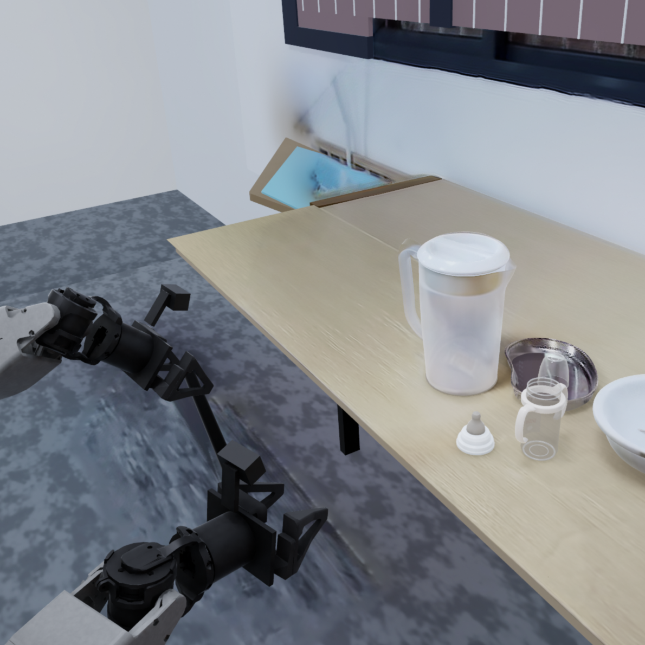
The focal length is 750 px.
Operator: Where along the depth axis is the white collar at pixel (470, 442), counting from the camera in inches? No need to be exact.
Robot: 40
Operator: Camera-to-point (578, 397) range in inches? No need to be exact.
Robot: 44
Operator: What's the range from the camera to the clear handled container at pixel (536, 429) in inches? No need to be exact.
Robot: 38
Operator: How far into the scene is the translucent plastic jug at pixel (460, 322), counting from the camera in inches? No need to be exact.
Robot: 42
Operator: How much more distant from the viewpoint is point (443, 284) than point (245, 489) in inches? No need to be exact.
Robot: 8
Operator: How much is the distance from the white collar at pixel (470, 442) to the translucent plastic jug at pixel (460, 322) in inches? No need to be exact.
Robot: 7
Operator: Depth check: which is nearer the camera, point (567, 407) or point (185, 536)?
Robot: point (185, 536)
